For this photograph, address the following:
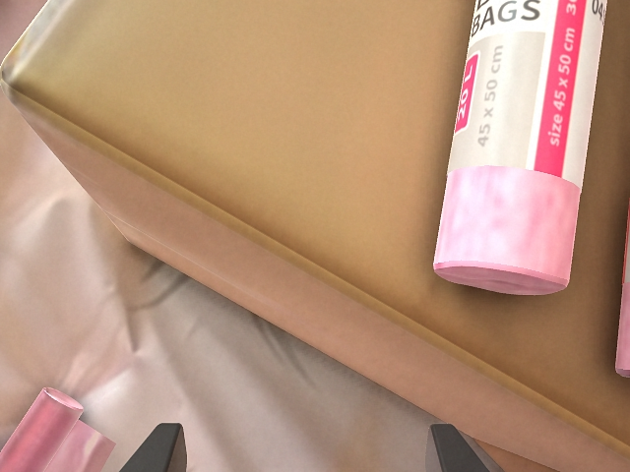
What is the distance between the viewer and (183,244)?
24.5 centimetres

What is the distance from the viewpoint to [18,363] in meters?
0.381

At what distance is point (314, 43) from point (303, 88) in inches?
0.43

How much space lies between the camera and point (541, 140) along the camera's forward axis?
0.438ft

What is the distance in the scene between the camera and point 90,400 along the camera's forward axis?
15.06 inches

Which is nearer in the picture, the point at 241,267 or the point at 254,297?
the point at 241,267

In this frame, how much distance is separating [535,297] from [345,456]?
0.891ft

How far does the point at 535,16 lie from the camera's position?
13.8cm

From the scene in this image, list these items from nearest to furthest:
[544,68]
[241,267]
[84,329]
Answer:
[544,68] → [241,267] → [84,329]

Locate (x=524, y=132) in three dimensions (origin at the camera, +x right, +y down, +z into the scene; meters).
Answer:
(0.041, -0.020, 0.134)

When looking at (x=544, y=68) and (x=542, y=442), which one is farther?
(x=542, y=442)

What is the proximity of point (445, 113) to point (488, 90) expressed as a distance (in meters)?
0.021

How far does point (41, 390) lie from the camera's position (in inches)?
14.36

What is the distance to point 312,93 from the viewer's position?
0.509 feet

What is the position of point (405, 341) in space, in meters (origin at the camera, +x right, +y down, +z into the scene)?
(0.024, 0.028, 0.178)

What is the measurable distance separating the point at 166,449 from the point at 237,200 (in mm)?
58

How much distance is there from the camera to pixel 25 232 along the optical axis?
0.390 meters
